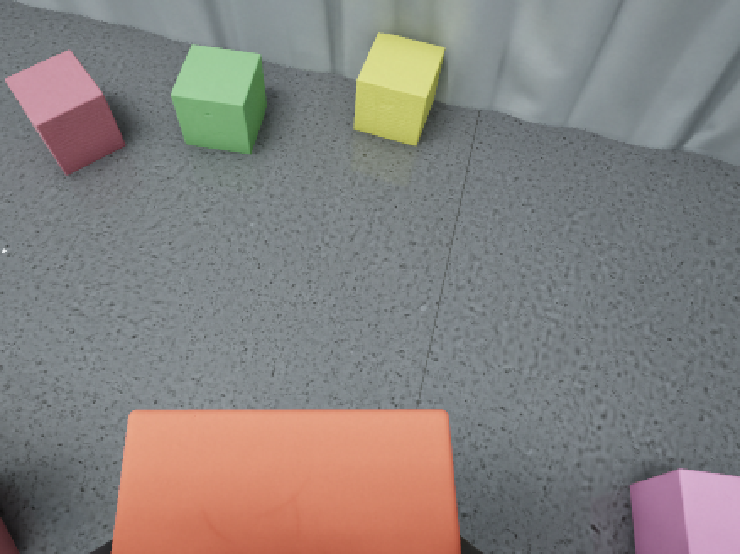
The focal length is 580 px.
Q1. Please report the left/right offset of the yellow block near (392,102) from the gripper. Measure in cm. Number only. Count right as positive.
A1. 6.0

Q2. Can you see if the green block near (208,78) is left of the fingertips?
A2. Yes

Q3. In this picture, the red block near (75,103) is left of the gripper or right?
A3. left

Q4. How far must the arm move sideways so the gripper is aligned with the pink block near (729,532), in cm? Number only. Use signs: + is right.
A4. 20.6

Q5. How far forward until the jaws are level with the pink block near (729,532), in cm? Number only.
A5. 9.7

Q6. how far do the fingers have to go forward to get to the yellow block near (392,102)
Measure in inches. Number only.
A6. 14.4

